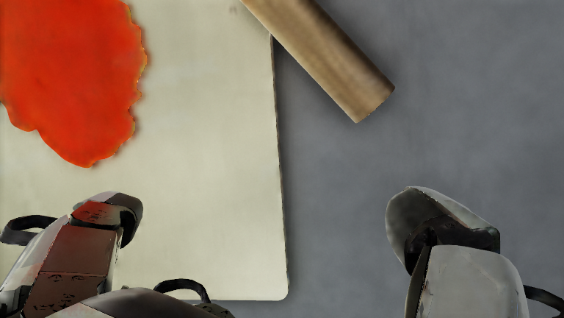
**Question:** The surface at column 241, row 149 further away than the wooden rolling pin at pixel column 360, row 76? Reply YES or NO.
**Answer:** YES

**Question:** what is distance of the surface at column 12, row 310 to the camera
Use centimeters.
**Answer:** 9.6 cm

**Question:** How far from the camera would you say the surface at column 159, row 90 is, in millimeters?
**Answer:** 242 mm

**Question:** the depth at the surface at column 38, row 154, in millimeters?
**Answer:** 261 mm

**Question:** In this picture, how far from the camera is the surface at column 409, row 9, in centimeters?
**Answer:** 22.3 cm

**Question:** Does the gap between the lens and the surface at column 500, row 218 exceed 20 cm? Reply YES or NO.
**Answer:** YES

